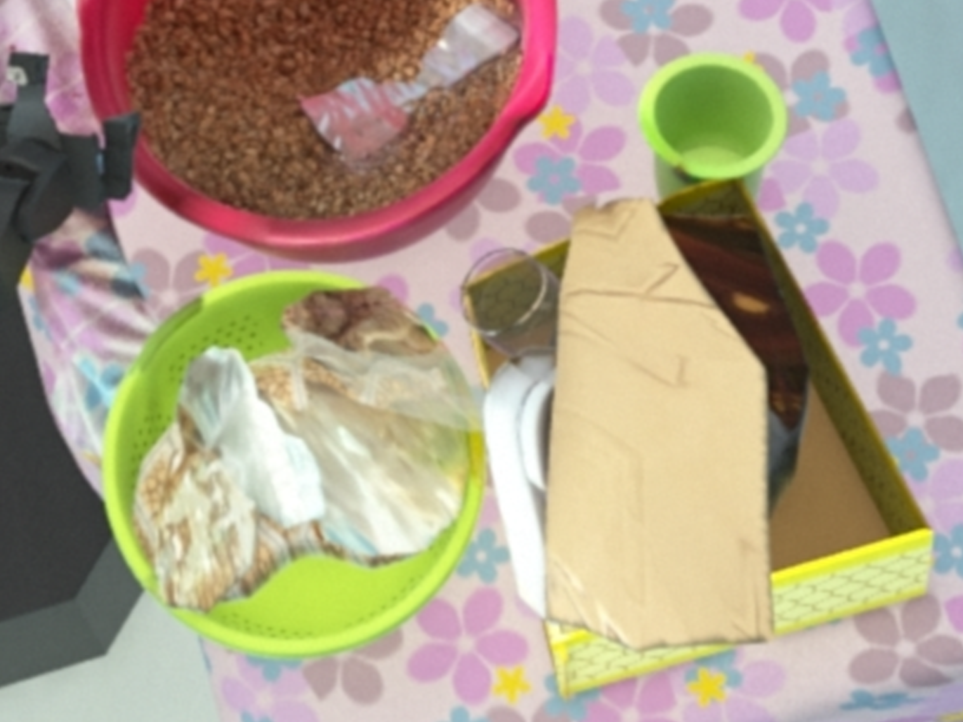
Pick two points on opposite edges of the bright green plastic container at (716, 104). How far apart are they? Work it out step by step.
True size ≈ 12.7 cm
Endpoints: (640, 124), (785, 131)
Apparent size = √((785 − 640)² + (131 − 124)²) = 145 px
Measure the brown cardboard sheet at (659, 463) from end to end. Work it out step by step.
True size ≈ 36.7 cm
Endpoints: (659, 217), (659, 648)
Apparent size = 648 − 217 = 431 px
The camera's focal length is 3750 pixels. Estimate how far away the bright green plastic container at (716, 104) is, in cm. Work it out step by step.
Distance = focal length × true size ÷ apparent size = 3750 × 12.7 ÷ 145 = 328.4 cm
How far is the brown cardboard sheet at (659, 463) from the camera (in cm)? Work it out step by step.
Distance = focal length × true size ÷ apparent size = 3750 × 36.7 ÷ 431 = 319.3 cm
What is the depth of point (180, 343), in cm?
328.2
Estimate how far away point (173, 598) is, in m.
3.137
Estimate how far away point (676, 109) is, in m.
3.358
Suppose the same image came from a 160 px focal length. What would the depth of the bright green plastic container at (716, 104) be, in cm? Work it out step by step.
Distance = focal length × true size ÷ apparent size = 160 × 12.7 ÷ 145 = 14.0 cm
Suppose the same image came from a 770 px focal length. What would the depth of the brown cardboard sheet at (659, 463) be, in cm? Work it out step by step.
Distance = focal length × true size ÷ apparent size = 770 × 36.7 ÷ 431 = 65.6 cm
